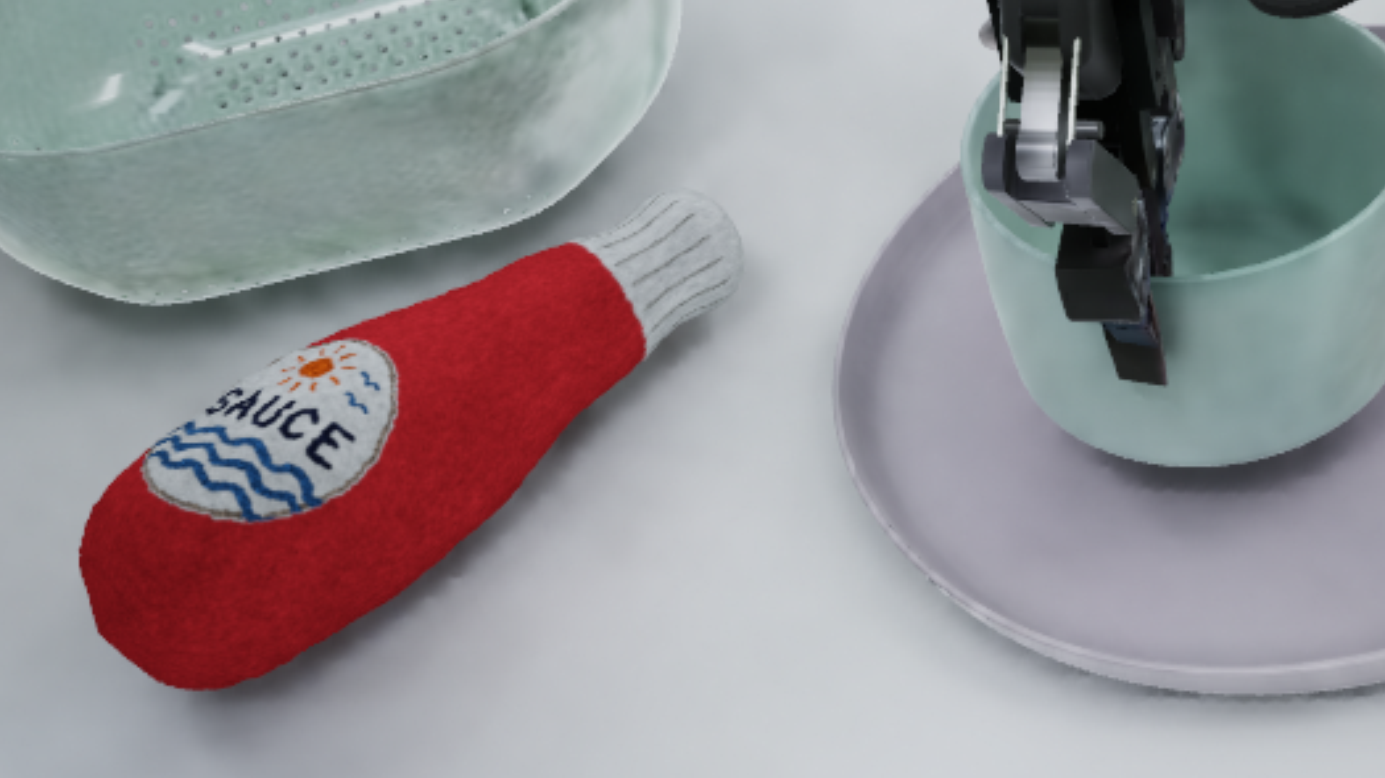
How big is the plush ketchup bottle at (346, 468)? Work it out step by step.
True span ≈ 22.9 cm
Endpoints: (100, 633), (727, 215)
Span in the image = sqrt((727 - 100)^2 + (633 - 215)^2) = 754 px
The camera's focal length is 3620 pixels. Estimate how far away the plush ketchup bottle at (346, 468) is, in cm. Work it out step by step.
Depth = focal length * true span / span in the image = 3620 * 22.9 / 754 = 109.9 cm
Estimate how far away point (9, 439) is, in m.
1.181
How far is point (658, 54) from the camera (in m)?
1.178
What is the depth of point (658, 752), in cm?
101.6
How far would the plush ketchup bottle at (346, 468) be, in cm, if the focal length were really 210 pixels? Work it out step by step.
Depth = focal length * true span / span in the image = 210 * 22.9 / 754 = 6.4 cm
